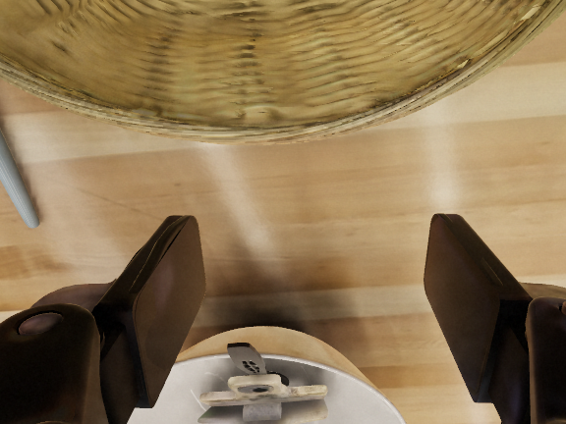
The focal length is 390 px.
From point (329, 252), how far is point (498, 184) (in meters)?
0.106

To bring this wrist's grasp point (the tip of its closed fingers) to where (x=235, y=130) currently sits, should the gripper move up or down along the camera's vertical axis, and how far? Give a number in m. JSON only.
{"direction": "up", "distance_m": 0.038}

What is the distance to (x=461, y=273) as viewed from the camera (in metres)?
0.073

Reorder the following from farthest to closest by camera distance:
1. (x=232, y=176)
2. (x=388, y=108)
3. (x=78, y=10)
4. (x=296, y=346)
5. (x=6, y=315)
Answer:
(x=6, y=315), (x=232, y=176), (x=296, y=346), (x=78, y=10), (x=388, y=108)

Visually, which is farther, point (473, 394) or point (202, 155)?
point (202, 155)

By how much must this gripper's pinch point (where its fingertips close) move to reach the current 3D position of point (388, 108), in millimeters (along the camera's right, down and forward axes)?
(29, -45, 32)

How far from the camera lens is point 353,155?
21.0 cm

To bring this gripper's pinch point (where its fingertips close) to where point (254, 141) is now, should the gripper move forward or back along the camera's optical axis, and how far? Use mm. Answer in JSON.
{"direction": "forward", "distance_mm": 41}

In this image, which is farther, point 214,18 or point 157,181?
point 157,181

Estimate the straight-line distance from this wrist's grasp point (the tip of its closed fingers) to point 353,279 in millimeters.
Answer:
159

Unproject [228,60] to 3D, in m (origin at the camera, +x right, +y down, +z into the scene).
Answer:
(-0.021, -0.060, 0.157)

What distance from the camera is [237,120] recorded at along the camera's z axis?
0.476ft

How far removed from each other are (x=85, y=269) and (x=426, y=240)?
217 millimetres

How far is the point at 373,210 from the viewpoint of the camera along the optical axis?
226 millimetres

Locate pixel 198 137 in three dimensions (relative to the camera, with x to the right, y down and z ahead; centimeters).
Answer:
(-3.0, -2.6, 14.3)

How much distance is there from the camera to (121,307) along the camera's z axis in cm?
6.3

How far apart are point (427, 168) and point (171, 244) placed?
168mm

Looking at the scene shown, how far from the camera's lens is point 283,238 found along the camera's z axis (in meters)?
0.241

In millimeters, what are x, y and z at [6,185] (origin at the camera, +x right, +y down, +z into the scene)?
(-149, -14, 227)

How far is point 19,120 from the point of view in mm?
218

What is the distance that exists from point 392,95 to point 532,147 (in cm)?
11.3

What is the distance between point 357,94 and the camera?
14.0 cm

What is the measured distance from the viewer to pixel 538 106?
0.617 feet

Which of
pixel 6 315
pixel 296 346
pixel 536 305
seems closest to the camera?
pixel 536 305

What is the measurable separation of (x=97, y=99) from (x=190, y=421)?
0.227 metres

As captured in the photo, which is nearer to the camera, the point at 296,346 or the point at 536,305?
the point at 536,305

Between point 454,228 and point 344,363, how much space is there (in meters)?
0.145
